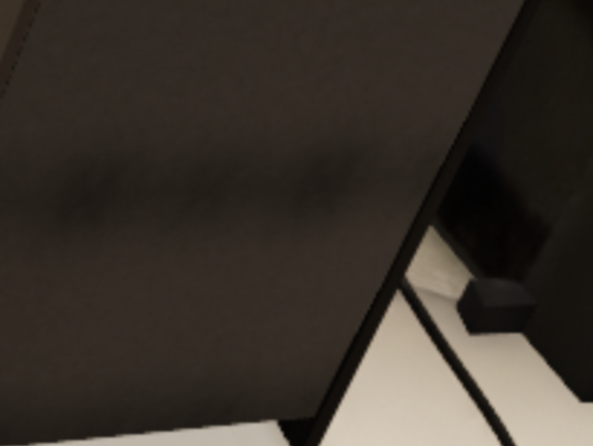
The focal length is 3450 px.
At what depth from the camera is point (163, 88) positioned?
1923 millimetres

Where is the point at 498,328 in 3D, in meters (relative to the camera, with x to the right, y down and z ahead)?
(0.141, 0.074, 2.411)

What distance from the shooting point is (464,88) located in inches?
80.39

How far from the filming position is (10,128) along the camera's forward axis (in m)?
1.891

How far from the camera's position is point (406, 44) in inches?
78.30

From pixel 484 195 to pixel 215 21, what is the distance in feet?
1.860

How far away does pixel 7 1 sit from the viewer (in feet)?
6.037

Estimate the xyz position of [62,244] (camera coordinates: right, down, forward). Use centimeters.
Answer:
(-13.5, 1.2, 198.4)

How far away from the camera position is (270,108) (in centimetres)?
197.7

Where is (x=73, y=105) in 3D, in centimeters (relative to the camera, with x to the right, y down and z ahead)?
(-12.3, -6.5, 190.0)

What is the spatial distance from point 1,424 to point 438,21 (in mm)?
364

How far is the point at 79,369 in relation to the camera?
81.75 inches

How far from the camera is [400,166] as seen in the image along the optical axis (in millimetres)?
2070

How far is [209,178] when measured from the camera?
199.8 cm

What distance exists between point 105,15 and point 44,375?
0.962 feet

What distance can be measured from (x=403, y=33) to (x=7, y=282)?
26.9cm
